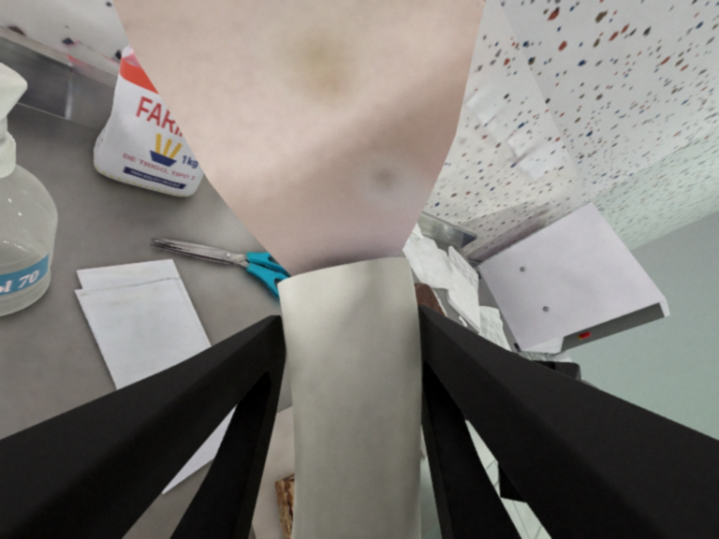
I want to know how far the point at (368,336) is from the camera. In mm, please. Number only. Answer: 62
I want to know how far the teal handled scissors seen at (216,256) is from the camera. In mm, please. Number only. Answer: 426
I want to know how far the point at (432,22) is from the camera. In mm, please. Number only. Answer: 86
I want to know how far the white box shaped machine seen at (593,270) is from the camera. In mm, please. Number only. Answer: 1132
